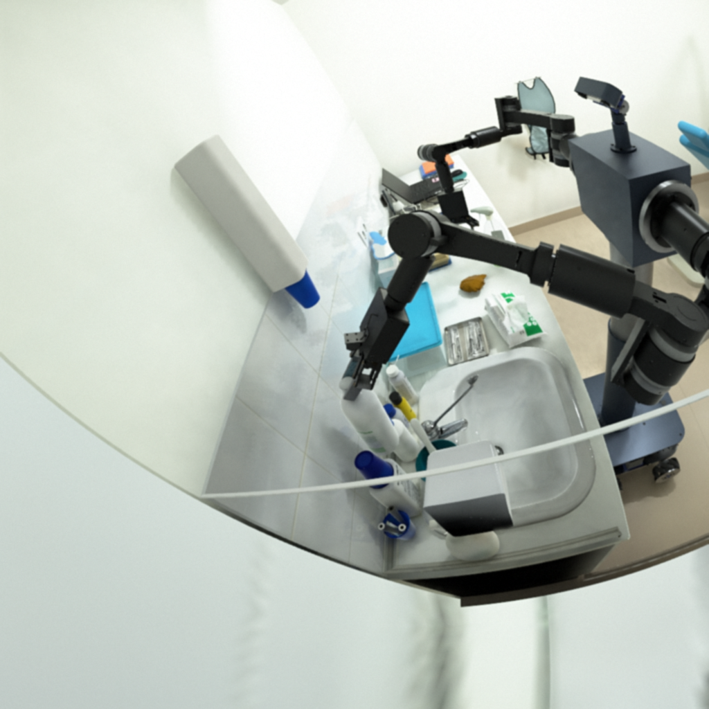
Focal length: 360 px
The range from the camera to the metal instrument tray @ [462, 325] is 125.0 centimeters.
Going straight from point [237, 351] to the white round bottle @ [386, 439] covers 39.6 centimeters.
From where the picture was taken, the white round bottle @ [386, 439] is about 79.6 centimeters away.
